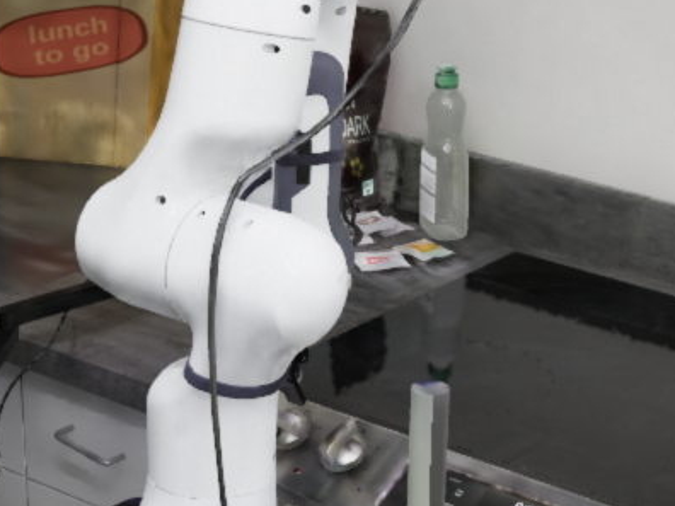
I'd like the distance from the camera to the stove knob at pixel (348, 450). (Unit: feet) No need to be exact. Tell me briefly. 8 ft.
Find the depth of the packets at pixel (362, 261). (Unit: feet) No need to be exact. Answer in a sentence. It's about 9 ft away.
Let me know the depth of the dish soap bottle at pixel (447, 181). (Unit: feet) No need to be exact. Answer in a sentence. I'd estimate 9 ft.
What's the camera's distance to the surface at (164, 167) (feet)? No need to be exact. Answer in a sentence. I'd estimate 6 ft.
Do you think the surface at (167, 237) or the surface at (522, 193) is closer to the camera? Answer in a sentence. It looks like the surface at (167, 237) is nearer.
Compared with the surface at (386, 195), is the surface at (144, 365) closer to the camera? yep
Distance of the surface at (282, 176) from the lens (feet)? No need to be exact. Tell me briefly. Maybe 7 ft.
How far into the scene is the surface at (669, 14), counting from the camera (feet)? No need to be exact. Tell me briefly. Estimated at 9 ft.
